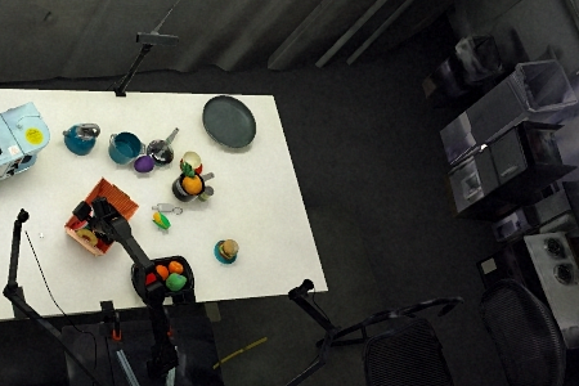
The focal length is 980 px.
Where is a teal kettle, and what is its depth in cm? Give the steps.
Pixel: (73, 144)
Endpoints: (64, 139), (96, 139)
Span in the image = 96 - 64 = 32 px
True span ≈ 12.0 cm
Distance from the camera = focal length * true span / span in the image = 980 * 12.0 / 32 = 367.5 cm
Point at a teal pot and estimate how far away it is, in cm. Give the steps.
Pixel: (128, 142)
Endpoints: (108, 147), (145, 147)
Span in the image = 145 - 108 = 37 px
True span ≈ 14.3 cm
Distance from the camera = focal length * true span / span in the image = 980 * 14.3 / 37 = 378.8 cm
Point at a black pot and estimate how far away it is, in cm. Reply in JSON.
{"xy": [178, 191], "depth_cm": 384.5}
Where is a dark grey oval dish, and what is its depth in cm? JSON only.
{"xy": [225, 122], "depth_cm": 416.3}
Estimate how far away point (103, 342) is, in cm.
354.5
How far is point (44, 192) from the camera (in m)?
3.66
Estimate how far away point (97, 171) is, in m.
3.80
